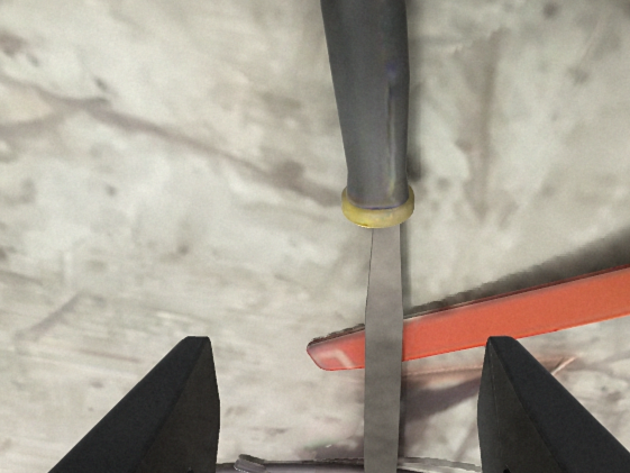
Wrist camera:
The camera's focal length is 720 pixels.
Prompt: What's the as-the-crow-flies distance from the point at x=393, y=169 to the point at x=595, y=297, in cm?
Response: Approximately 5.8 cm

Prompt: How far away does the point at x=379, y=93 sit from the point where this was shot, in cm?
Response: Approximately 12.1 cm

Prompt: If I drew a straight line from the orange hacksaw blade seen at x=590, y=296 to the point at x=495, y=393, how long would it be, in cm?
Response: Approximately 8.6 cm

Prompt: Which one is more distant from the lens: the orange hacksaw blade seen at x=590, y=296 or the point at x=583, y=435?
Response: The orange hacksaw blade seen at x=590, y=296

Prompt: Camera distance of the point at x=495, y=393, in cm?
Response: Approximately 7.9 cm

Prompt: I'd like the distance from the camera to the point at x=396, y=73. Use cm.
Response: Approximately 11.9 cm

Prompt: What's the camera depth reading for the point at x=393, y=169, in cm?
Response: Approximately 13.2 cm

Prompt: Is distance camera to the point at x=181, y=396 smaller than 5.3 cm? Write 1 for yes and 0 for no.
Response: 0

